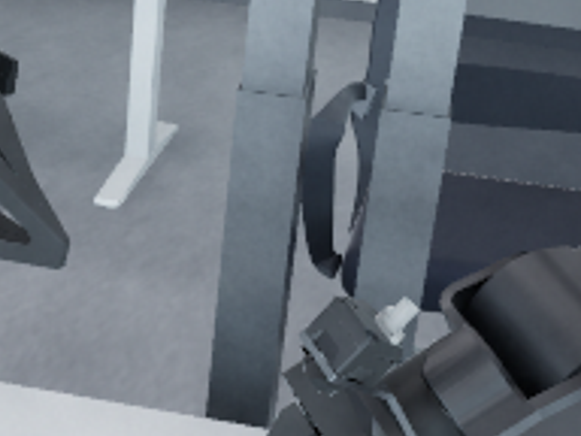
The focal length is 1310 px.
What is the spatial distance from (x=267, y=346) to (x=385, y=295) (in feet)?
0.303

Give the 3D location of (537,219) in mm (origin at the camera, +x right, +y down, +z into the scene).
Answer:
(360, 3, 1929)

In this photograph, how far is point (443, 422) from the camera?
53.5cm

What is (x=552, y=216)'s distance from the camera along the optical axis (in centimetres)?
194.7

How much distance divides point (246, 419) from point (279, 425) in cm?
40.3

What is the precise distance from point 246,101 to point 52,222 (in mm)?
353

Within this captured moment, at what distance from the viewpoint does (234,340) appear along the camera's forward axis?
0.921m

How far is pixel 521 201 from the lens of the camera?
1993mm

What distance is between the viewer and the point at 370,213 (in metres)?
0.875

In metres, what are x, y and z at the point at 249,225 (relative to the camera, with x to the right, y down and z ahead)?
(-0.028, 0.005, 0.888)

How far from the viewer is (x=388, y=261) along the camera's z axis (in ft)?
2.909

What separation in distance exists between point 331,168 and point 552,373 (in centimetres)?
133.4

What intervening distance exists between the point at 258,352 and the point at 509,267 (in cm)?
38.6

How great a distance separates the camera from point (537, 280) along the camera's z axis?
0.556 meters

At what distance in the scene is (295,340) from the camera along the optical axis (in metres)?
2.519

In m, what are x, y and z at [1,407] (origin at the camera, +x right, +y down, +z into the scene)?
(-0.172, 0.113, 0.775)

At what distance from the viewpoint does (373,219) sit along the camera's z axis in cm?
87.7
